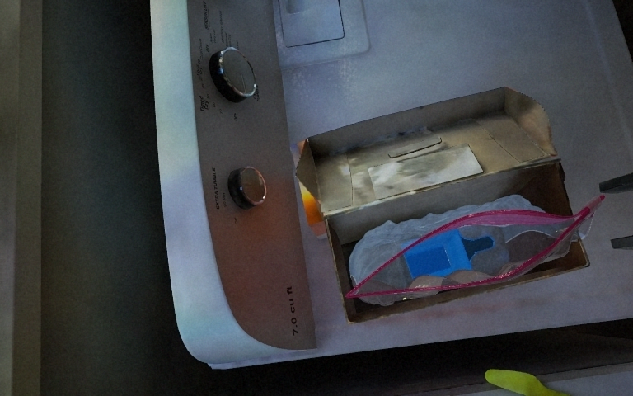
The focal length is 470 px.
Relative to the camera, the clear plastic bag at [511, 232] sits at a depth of 23 in.
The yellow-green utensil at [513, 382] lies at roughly 24 in from the camera.
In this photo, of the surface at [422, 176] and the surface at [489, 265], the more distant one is the surface at [489, 265].
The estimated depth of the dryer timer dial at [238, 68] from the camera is 24 in.
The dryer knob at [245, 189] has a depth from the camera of 22 in.
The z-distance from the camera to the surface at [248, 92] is 24 in.
